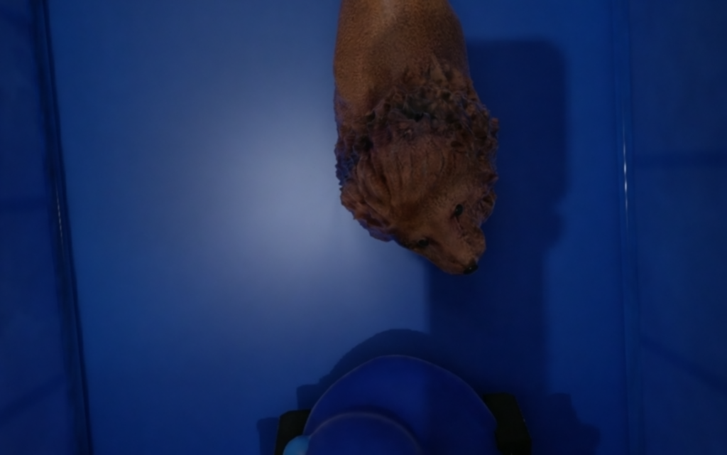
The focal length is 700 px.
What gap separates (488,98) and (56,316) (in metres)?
0.131

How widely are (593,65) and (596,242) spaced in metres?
0.048

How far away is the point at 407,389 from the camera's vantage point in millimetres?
159

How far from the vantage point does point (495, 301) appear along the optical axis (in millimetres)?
193

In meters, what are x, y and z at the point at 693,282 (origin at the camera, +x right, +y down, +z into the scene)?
(0.073, 0.012, 0.154)

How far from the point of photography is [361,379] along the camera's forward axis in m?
0.162

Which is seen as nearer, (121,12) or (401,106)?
(401,106)

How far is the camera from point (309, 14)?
187 millimetres

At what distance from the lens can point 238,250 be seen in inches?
7.59

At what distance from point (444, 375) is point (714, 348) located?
0.059m

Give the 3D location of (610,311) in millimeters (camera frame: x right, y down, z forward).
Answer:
(69, 23, 193)

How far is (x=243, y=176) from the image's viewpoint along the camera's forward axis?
0.191 metres

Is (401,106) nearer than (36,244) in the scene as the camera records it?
Yes

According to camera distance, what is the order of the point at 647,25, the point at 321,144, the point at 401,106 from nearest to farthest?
the point at 401,106 → the point at 647,25 → the point at 321,144

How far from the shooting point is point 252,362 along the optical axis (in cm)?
19.5

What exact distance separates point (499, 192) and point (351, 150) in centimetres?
7.2

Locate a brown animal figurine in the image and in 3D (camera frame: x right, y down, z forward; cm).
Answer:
(407, 119), at (0.8, -1.9, 12.2)

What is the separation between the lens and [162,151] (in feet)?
0.626
